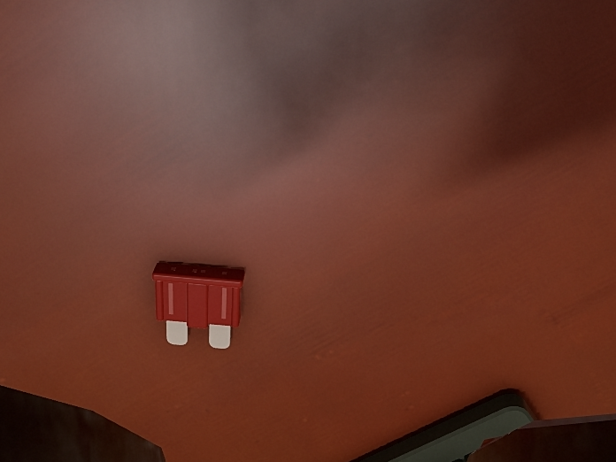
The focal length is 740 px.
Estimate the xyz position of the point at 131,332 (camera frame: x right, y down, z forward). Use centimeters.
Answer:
(-4.1, 2.3, 17.0)

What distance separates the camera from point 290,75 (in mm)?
142

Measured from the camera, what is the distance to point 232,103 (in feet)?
0.474

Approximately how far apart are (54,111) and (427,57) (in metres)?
0.073

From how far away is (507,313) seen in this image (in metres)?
0.164

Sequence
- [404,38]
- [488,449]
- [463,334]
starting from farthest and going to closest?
[463,334] > [404,38] > [488,449]

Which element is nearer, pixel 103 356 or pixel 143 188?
pixel 143 188

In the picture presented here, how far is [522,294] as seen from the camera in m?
0.162

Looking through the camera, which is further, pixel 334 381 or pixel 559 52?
pixel 334 381

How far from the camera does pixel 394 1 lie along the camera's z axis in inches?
5.30

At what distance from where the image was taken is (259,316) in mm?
167

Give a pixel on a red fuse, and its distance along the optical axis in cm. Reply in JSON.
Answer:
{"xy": [181, 299], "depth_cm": 16.1}

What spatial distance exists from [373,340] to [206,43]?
0.075 meters

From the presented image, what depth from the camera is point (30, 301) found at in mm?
167

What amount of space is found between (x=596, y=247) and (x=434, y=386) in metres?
0.049

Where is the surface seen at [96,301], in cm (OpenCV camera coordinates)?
(-4.8, 1.6, 16.7)

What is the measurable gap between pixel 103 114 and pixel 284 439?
0.296 ft

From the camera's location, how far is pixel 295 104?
144 mm
